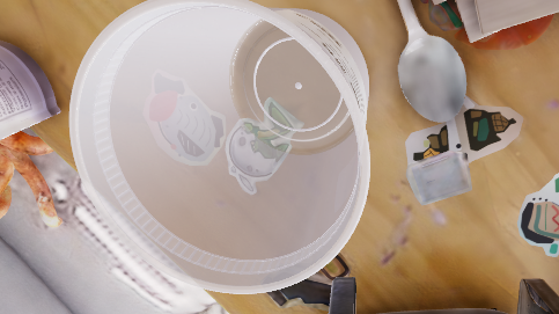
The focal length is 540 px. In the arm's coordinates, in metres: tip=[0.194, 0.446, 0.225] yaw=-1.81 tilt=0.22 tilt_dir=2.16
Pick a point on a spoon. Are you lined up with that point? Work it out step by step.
Spoon: at (441, 97)
Spot straight below the gripper: (435, 137)
Error right in the image: about 0.002 m
Error up in the image: about 0.026 m
Image right, in the arm's axes = (cos(yaw), sin(yaw)) = (cos(-1.81), sin(-1.81)) = (-0.237, -0.972)
Image up, in the arm's axes = (-sin(yaw), cos(yaw)) = (0.972, -0.237)
Move = error right * image right + error up * image up = 0.002 * (-0.237, -0.972) + 0.026 * (0.972, -0.237) = (0.025, -0.008) m
Target = tip + move = (0.194, 0.446) + (0.025, -0.008) = (0.219, 0.438) m
Length of the move = sqrt(0.025^2 + (-0.008)^2) = 0.026 m
Lined up (within 0.02 m)? 0.026 >= 0.02, so no
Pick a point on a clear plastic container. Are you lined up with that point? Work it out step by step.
Clear plastic container: at (207, 88)
Spot straight below the gripper: (435, 137)
Error right in the image: about -0.128 m
Error up in the image: about 0.034 m
Image right, in the arm's axes = (cos(yaw), sin(yaw)) = (cos(-1.81), sin(-1.81)) = (-0.237, -0.972)
Image up, in the arm's axes = (-sin(yaw), cos(yaw)) = (0.972, -0.237)
Move = error right * image right + error up * image up = -0.128 * (-0.237, -0.972) + 0.034 * (0.972, -0.237) = (0.063, 0.116) m
Target = tip + move = (0.194, 0.446) + (0.063, 0.116) = (0.257, 0.562) m
Length of the move = sqrt(0.063^2 + 0.116^2) = 0.132 m
Lined up (within 0.02 m)? 0.132 >= 0.02, so no
